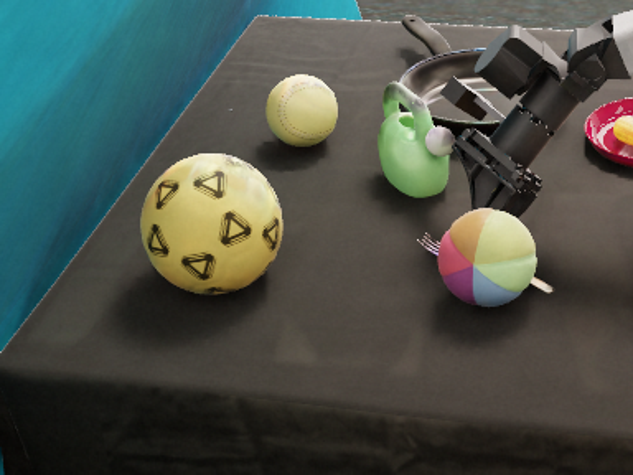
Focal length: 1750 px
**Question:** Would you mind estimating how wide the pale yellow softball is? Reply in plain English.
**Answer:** Approximately 0.09 m.

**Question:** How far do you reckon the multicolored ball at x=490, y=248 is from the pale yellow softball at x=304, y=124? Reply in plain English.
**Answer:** Close to 0.46 m.

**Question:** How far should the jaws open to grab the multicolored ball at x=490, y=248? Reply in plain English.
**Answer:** Maybe 0.11 m.

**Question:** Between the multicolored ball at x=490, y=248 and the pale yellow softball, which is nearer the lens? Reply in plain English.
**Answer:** The multicolored ball.

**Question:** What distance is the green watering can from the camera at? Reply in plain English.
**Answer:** Roughly 2.15 m.

